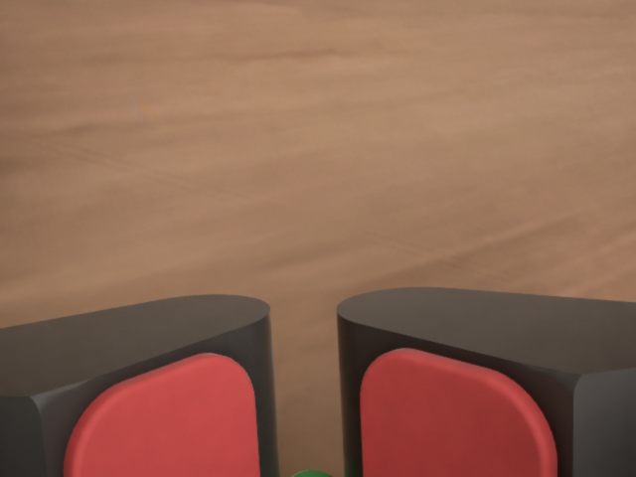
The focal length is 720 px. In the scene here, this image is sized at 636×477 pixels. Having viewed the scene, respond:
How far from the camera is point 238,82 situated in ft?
0.870

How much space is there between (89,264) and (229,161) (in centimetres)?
6.1

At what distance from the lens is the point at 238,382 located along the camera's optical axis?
4.02 inches

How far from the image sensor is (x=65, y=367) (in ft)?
0.299

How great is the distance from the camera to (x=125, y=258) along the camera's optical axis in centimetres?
20.5

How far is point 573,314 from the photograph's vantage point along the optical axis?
103 millimetres

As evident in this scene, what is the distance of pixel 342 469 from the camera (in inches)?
7.33

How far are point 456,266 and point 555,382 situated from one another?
0.531 ft

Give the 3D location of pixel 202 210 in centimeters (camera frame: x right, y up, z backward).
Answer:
(-3.6, 0.9, -22.4)

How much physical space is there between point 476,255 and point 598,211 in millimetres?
68

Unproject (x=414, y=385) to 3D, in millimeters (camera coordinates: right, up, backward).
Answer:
(13, -19, -94)

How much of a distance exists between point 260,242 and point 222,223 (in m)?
0.013

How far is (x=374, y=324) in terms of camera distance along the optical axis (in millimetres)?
103

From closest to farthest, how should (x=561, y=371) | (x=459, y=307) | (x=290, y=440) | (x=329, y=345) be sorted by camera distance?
1. (x=561, y=371)
2. (x=459, y=307)
3. (x=290, y=440)
4. (x=329, y=345)

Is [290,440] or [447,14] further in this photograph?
[447,14]

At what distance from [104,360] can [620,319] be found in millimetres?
69

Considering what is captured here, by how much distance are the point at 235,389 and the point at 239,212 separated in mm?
130

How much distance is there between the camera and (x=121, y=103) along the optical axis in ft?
0.791

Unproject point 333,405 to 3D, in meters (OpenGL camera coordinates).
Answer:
(0.004, -0.045, -0.197)

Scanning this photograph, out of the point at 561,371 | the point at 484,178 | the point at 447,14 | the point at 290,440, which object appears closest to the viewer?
the point at 561,371

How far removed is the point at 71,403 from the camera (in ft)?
0.277

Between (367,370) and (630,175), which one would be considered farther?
(630,175)

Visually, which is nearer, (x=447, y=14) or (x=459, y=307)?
(x=459, y=307)
